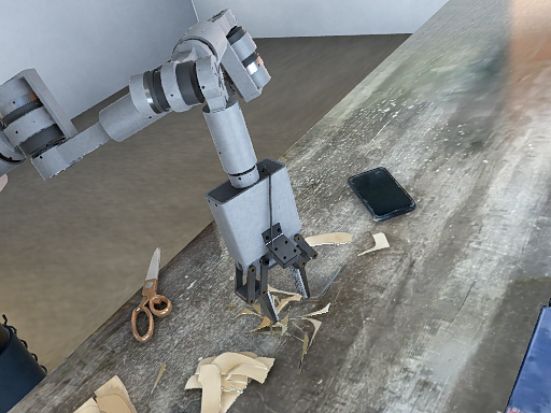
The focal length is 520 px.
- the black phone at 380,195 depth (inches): 37.8
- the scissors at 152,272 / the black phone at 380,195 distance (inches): 17.2
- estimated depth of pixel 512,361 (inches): 24.9
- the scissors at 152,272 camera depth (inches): 36.8
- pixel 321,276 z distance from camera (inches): 33.0
